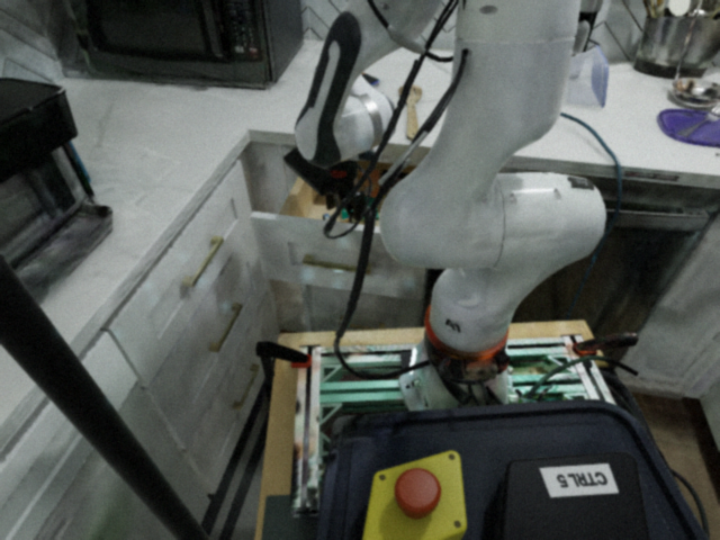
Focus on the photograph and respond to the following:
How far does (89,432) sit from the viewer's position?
29.7 centimetres

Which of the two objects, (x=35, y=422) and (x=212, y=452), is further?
(x=212, y=452)

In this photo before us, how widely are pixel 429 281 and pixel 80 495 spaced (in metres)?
0.944

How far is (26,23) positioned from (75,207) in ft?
2.535

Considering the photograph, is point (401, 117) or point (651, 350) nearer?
point (401, 117)

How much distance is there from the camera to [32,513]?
2.104ft

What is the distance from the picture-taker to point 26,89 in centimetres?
66.1

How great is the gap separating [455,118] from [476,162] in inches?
1.97

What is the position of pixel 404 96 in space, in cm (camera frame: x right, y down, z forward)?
(6.0, -23.4, 61.8)

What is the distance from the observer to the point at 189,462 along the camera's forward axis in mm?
1119

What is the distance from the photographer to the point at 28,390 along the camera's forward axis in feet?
1.913

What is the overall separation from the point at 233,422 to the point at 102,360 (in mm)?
664

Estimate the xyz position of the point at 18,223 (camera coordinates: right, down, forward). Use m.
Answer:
(-0.501, -0.069, 0.675)

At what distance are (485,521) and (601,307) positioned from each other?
3.219 ft

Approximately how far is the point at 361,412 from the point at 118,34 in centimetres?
114.9

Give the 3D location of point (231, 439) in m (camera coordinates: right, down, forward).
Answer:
(-0.367, 0.483, 1.311)

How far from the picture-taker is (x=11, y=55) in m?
1.161

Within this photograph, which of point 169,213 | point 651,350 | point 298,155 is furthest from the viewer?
point 651,350

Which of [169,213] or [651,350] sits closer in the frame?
[169,213]

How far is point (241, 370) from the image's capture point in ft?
4.286

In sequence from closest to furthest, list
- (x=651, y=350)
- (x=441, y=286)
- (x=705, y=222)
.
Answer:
(x=441, y=286) → (x=705, y=222) → (x=651, y=350)

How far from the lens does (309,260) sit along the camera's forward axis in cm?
97.4

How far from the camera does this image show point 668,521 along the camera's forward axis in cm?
46.3
